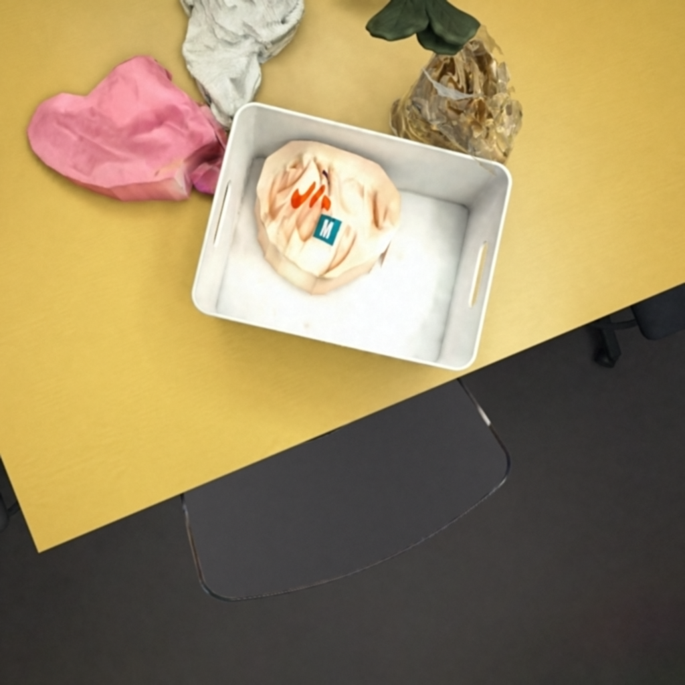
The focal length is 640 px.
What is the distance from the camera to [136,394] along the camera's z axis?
0.96 m

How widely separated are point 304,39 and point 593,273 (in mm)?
594

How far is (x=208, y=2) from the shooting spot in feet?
3.15

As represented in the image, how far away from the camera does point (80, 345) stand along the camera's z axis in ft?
3.16

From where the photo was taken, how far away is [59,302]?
0.96 metres

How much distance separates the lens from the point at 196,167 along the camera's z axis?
973 millimetres

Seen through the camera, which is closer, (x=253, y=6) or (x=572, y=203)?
(x=253, y=6)

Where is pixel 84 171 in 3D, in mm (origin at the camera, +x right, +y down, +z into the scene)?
(-377, -250, 939)

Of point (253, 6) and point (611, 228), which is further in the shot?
point (611, 228)

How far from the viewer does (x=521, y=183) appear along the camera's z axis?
1.04 metres

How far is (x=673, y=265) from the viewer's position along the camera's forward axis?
104.9cm

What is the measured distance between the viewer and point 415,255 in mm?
1011

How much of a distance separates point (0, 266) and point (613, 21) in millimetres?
1055

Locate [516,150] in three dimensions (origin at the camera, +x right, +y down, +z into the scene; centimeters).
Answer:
(28.1, -31.0, 103.9)

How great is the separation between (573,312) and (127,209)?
0.72 meters

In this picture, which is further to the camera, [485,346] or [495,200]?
[485,346]

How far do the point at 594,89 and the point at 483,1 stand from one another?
0.23 m
